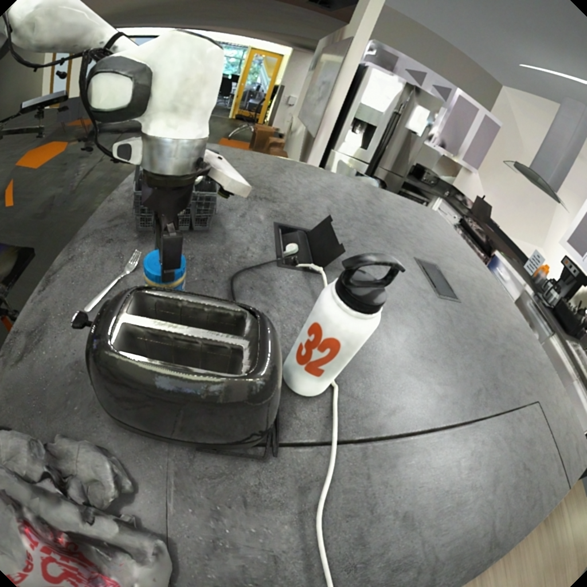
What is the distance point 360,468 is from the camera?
396mm

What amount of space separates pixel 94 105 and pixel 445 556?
0.85 m

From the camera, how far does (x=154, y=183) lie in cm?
29.7

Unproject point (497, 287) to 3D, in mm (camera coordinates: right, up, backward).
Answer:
(1056, 31, -1168)

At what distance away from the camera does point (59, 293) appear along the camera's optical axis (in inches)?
17.08

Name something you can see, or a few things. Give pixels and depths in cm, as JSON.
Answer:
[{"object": "silver fork", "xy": [129, 267], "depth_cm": 54.1}, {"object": "white water bottle", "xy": [351, 329], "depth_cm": 34.0}, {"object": "white power cord", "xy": [328, 481], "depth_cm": 34.2}, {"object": "black toaster", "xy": [151, 351], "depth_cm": 30.6}]

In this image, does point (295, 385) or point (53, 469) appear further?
point (295, 385)

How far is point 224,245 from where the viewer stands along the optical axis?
0.71 meters

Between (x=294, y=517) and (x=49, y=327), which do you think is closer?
(x=294, y=517)

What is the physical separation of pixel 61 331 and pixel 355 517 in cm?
59.9

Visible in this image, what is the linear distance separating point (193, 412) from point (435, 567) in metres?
0.49

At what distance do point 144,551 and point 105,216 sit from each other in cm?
78.0

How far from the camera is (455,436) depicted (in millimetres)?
484

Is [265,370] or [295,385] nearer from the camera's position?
[265,370]

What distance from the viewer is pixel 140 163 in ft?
0.93

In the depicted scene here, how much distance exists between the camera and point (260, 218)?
0.86 meters

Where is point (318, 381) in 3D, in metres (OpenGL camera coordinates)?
(0.040, -0.140, -0.428)

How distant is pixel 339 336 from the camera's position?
0.35 metres
